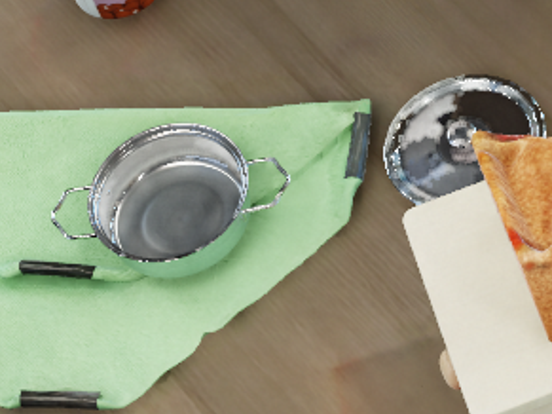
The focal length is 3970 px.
How far away from the viewer does the steel pot at [179, 219] sit (centimeters)? Answer in a sentence.
That's 237 cm.
Guess how far pixel [365, 259] is from the lens. Use centimeters. Answer in a sentence.
It's 233 cm away.
What's the spatial distance between the steel pot at [179, 219] and pixel [420, 154] (centimeters)? Tell me briefly.
Around 15 cm, point to point.
Report the depth value at pixel [528, 57]. Use centimeters. Tell me briefly.
Maybe 238 cm.
which is deeper pixel [40, 38] or pixel [524, 164]
Answer in a sentence.
My answer is pixel [40, 38].
Estimate the camera's range to pixel [420, 154]. Use centimeters. Tell me briefly.
Roughly 236 cm.
